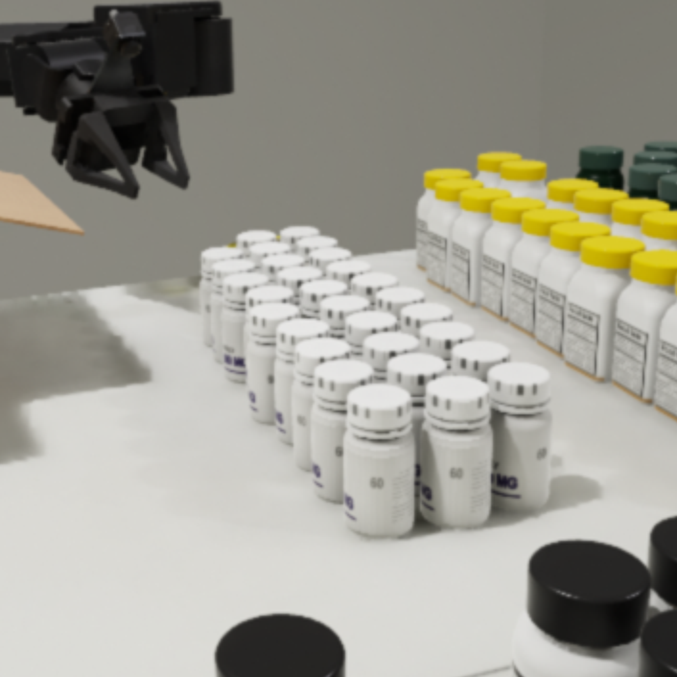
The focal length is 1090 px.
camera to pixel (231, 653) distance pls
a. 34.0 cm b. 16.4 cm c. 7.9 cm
a
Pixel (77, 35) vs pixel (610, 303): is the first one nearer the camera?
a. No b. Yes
a
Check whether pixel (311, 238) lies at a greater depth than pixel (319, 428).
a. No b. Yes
b
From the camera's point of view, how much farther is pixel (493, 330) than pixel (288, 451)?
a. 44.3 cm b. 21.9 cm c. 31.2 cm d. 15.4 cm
b
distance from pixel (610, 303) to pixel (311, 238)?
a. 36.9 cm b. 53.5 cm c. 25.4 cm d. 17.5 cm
c
